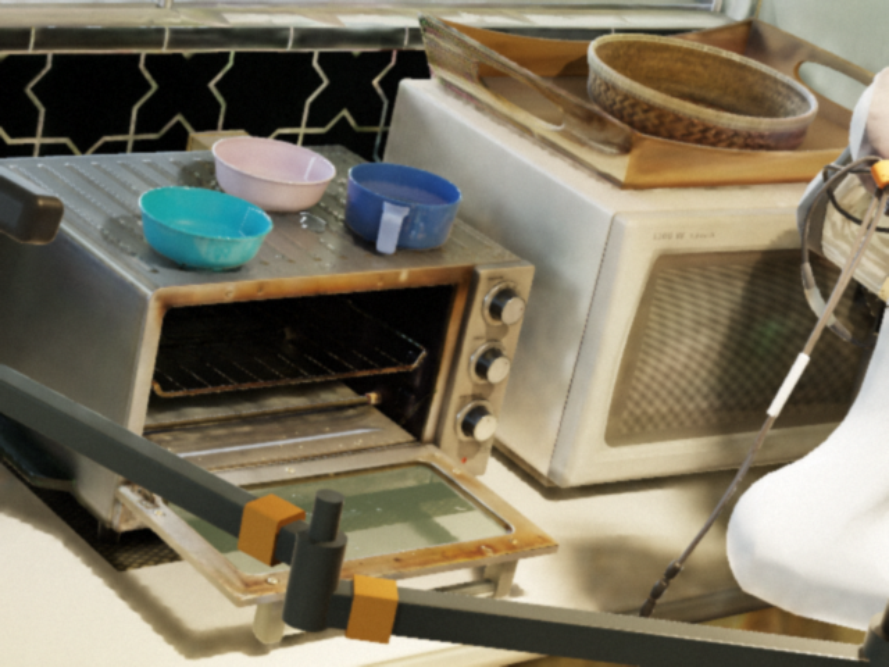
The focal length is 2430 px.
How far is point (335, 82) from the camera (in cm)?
260.4
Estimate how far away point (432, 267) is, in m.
2.191
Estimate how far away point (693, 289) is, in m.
2.353
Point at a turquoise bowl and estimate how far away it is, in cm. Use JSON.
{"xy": [200, 229], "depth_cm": 212.9}
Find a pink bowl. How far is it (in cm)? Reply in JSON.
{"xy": [285, 178], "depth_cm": 229.8}
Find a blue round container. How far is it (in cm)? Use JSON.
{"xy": [395, 221], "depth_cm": 217.1}
